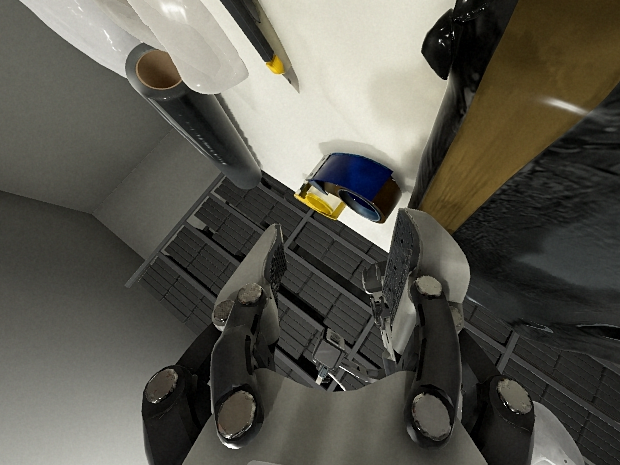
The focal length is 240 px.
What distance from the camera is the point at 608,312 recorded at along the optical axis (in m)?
0.18

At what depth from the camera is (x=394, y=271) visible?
11.0 centimetres

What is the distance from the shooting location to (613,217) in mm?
109

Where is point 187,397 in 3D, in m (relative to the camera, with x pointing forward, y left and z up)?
(0.074, 0.033, -0.045)

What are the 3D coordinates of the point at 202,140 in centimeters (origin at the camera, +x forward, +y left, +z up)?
(52.7, 22.7, 20.8)

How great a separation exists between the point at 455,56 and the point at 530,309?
0.33 meters

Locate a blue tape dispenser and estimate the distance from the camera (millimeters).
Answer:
[373, 176], 308 millimeters

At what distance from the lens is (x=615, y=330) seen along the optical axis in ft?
0.63

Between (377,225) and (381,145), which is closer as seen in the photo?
(381,145)

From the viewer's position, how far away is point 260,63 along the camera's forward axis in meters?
0.29

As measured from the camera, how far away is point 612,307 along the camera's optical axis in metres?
0.17

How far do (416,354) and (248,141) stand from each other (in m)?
0.70

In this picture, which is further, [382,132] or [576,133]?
[382,132]

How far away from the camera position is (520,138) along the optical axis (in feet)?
0.35

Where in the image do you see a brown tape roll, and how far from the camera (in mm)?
[383,202], 311 mm

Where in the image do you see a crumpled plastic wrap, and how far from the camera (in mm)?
[173, 14], 257 mm

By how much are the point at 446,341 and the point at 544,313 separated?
325 mm

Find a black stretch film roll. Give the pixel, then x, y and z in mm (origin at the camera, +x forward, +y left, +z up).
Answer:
(141, 66), at (406, 277, 285)

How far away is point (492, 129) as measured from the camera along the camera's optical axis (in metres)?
0.11

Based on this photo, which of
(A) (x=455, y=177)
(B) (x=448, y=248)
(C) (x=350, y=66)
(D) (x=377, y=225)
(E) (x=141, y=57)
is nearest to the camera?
(B) (x=448, y=248)

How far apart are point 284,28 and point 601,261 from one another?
31.3 centimetres
